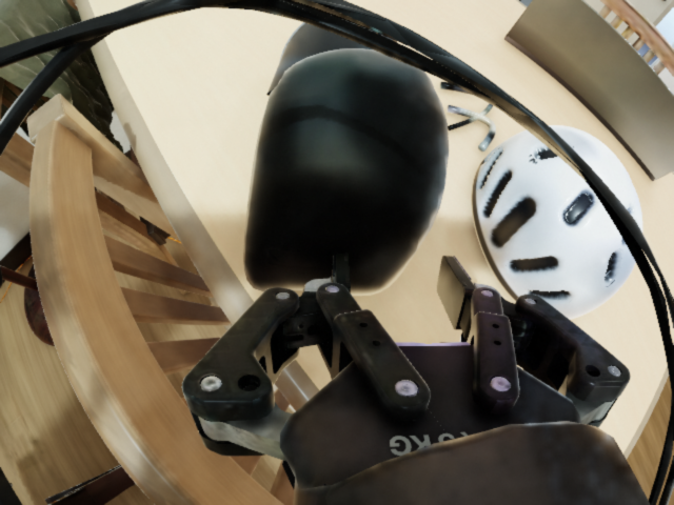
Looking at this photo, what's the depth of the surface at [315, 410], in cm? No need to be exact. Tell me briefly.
From the viewpoint of this photo, the surface at [315, 410] is 7 centimeters away.

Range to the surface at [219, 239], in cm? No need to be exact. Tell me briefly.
The estimated depth of the surface at [219, 239] from the camera is 26 centimeters.

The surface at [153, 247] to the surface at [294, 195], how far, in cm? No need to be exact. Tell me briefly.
The surface at [294, 195] lies at a distance from the surface at [153, 247] of about 57 centimeters.

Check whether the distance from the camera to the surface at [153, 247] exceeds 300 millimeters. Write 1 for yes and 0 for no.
1

